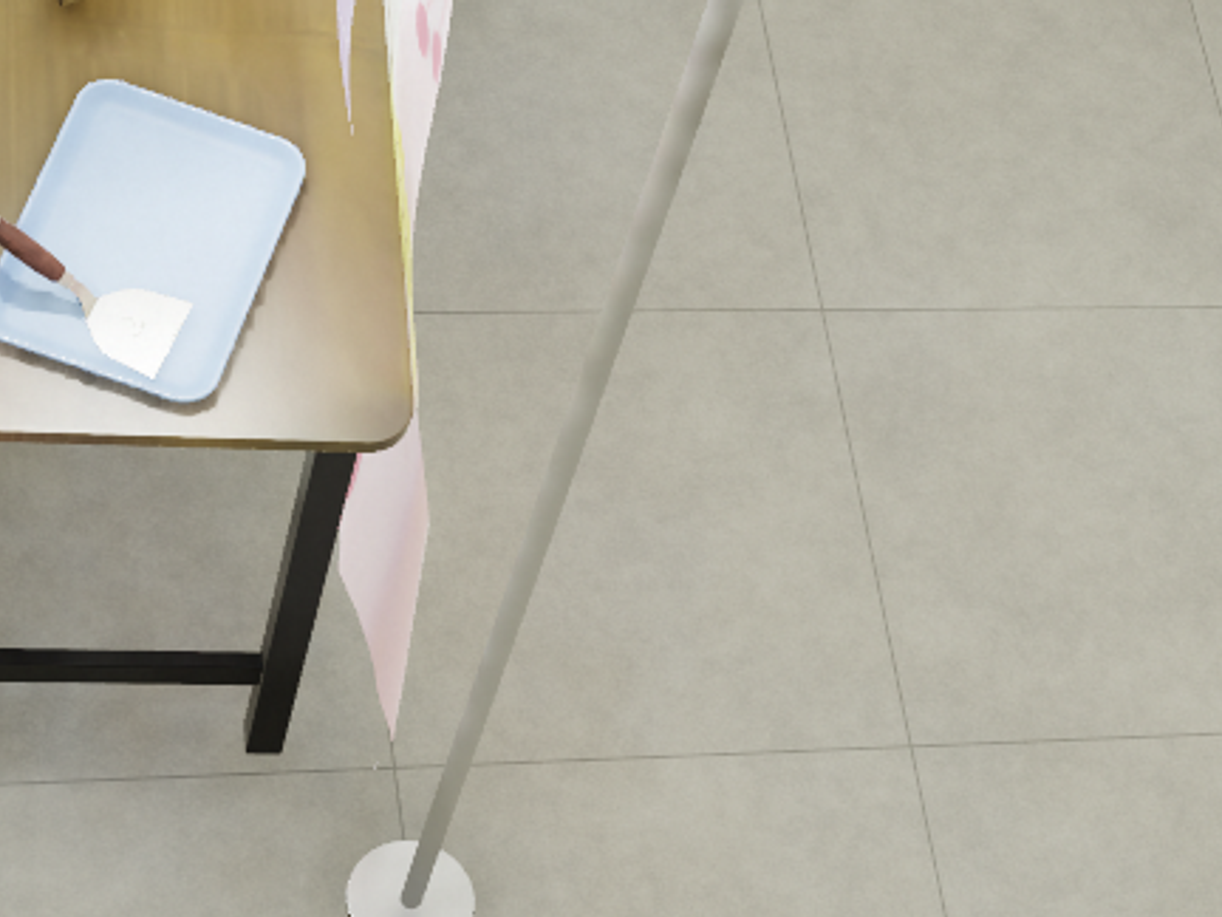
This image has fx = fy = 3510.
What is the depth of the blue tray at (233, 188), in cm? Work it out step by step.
Actual size ≈ 22.2 cm
Edge pixels: (31, 193), (256, 288)
Size in the image = √((256 − 31)² + (288 − 193)²) = 244 px
Depth = focal length × actual size ÷ size in the image = 3510 × 22.2 ÷ 244 = 319.4 cm
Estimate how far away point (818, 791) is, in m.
3.966
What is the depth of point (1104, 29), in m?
4.610
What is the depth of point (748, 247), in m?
4.309
